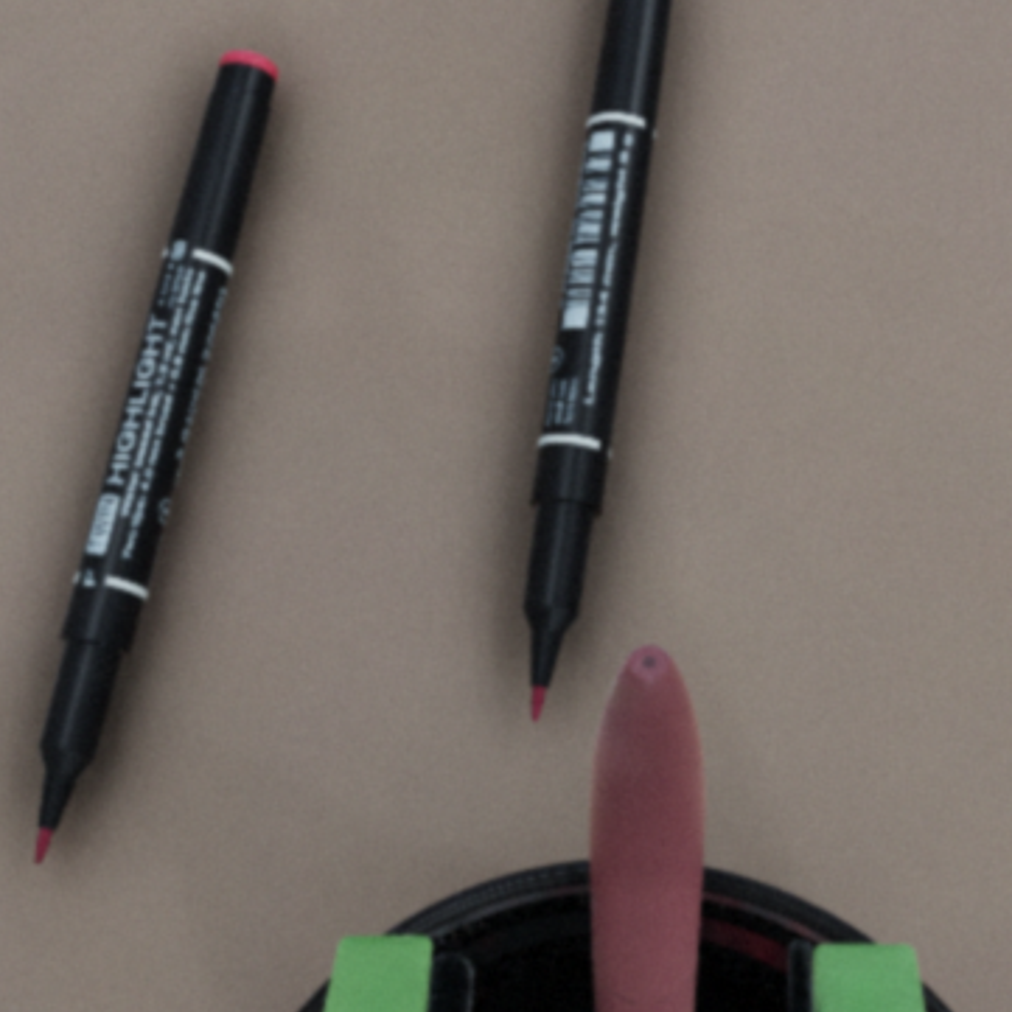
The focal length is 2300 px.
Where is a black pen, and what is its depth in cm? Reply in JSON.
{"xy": [124, 489], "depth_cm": 33.1}
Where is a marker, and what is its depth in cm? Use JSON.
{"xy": [606, 152], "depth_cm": 34.3}
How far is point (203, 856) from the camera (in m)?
0.326
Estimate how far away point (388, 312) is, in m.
0.349
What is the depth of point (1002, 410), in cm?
33.9
